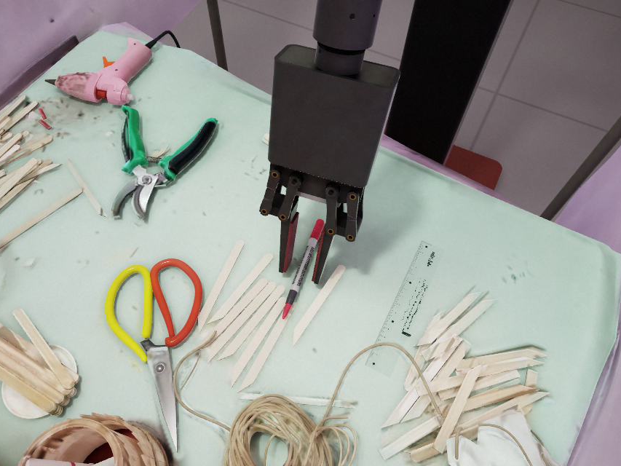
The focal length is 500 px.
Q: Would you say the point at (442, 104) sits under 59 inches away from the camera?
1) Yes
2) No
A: 1
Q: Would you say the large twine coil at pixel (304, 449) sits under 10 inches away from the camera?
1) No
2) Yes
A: 1
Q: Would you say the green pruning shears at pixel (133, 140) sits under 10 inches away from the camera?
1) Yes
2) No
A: 2
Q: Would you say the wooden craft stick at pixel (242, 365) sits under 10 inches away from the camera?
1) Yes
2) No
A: 2
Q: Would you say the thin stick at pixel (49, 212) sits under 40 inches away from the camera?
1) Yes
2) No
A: 1
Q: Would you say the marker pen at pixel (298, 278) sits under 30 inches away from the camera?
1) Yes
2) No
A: 1
